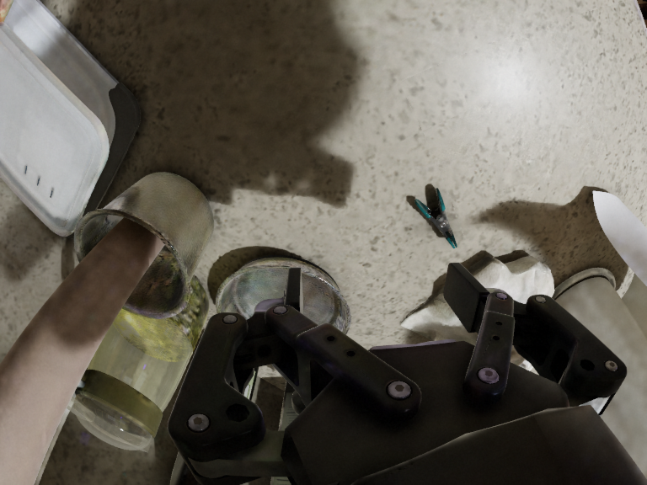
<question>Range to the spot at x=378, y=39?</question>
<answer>0.176 m</answer>
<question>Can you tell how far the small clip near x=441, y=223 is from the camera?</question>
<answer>0.237 m</answer>
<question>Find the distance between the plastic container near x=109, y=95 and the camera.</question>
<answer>0.194 m</answer>
